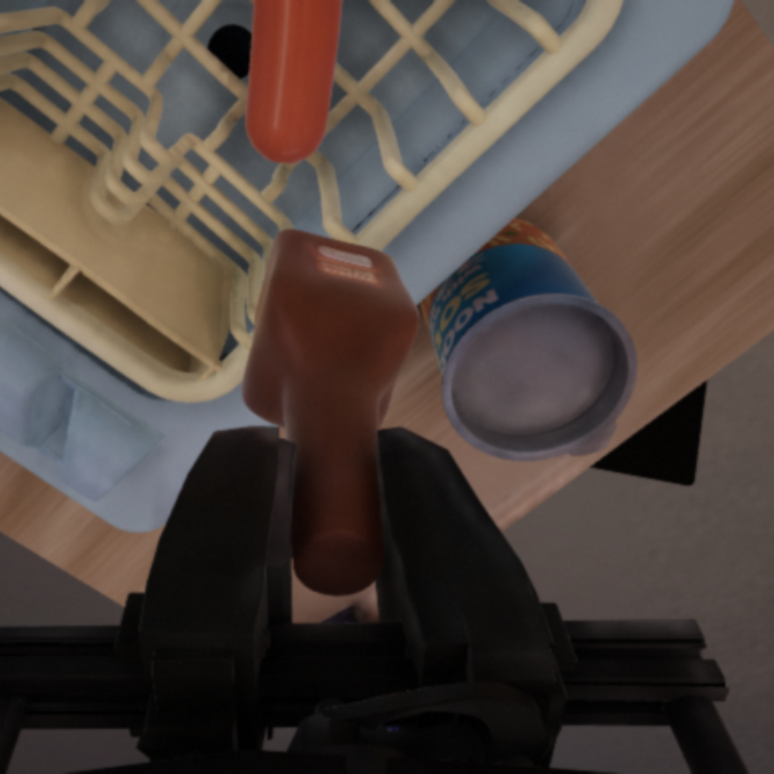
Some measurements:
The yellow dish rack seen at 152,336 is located 15 centimetres from the end effector's fingertips.
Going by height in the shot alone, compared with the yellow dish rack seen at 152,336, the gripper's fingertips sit lower.
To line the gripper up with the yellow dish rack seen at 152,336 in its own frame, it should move 6 centimetres to the left and 4 centimetres down.
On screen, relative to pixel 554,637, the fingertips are higher.
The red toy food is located 14 centimetres from the end effector's fingertips.
